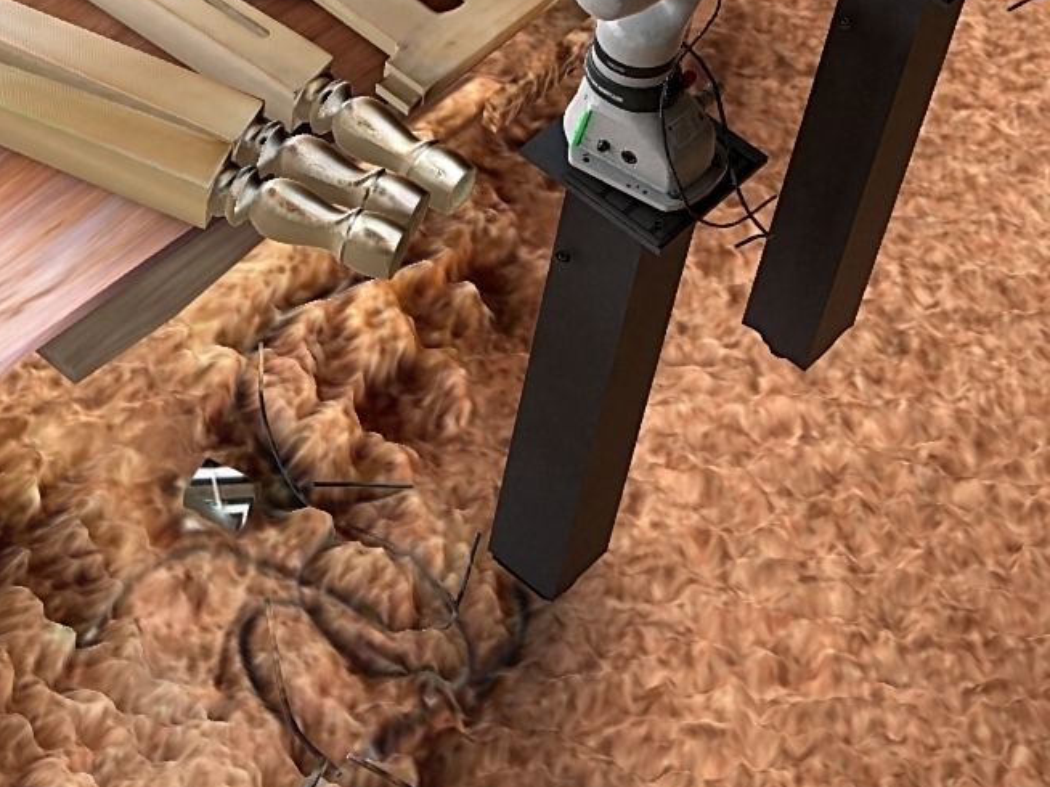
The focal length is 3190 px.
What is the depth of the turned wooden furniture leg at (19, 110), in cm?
424.0
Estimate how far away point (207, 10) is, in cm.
426.1
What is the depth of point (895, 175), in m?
4.940
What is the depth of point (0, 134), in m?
4.179
